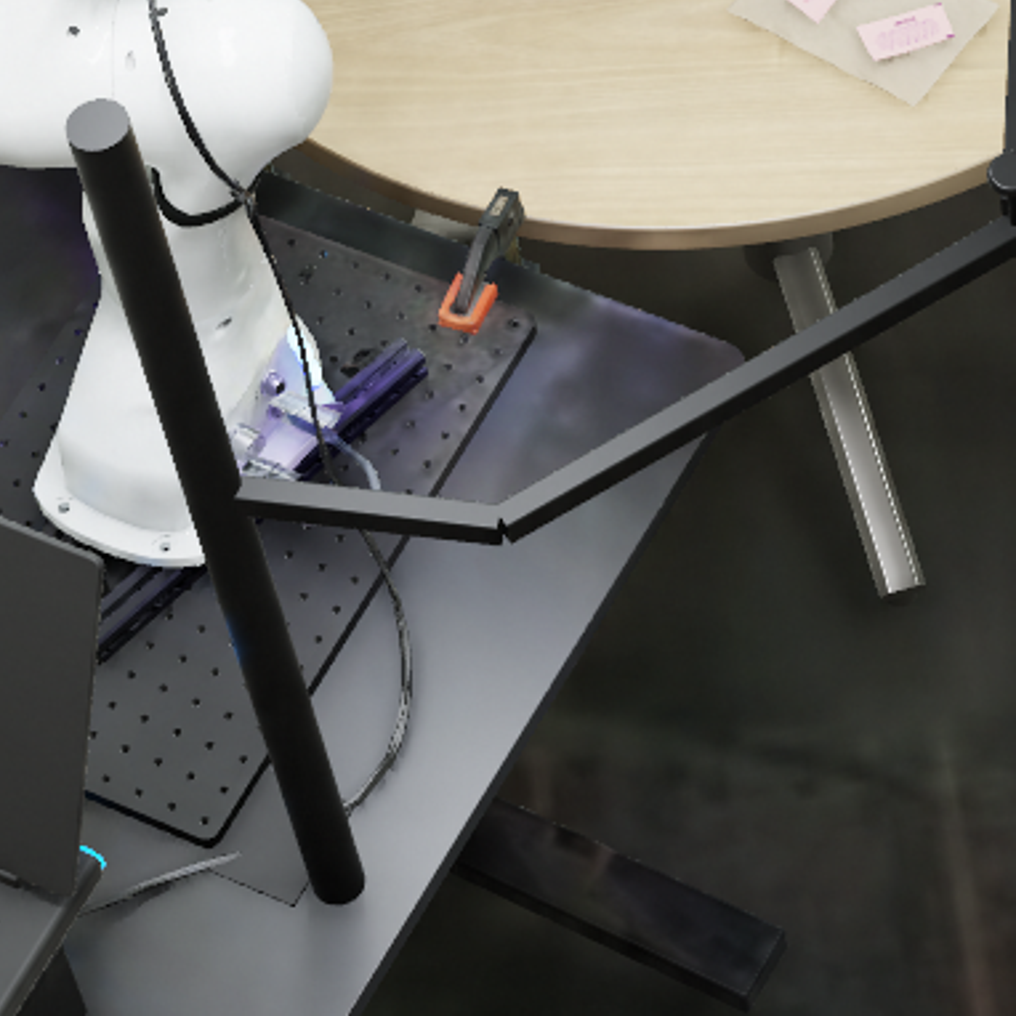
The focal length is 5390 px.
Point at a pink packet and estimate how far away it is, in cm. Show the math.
Pixel: (879, 41)
Endpoints: (864, 44), (946, 21)
Apparent span = sqrt((946 - 864)**2 + (44 - 21)**2) = 85 px
Real span ~ 6.1 cm
Distance from the camera = focal length * real span / apparent span = 5390 * 6.1 / 85 = 386.8 cm
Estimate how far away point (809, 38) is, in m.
3.88
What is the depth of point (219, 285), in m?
3.52
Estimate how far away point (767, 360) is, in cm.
308.7
